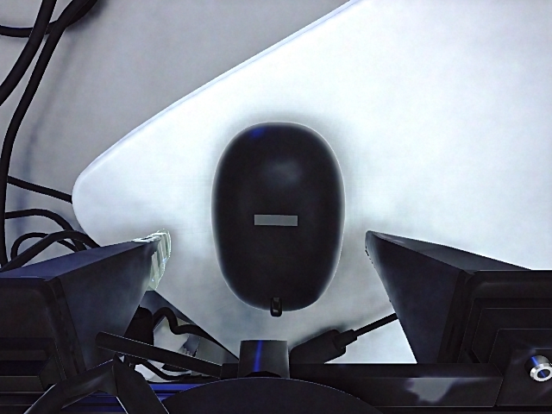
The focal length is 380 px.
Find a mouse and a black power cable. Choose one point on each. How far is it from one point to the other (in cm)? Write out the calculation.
Mouse: at (285, 182), depth ~ 14.4 cm
Black power cable: at (333, 339), depth ~ 22.2 cm
Difference across the image ~ 9.3 cm
Depth difference = 22.2 - 14.4 = 7.8 cm
Distance = sqrt(difference across the image**2 + depth difference**2) = sqrt(9.3**2 + 7.8**2) = 12.1 cm
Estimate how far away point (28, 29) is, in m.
0.189
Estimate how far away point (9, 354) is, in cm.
9.3
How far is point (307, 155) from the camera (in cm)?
14.5
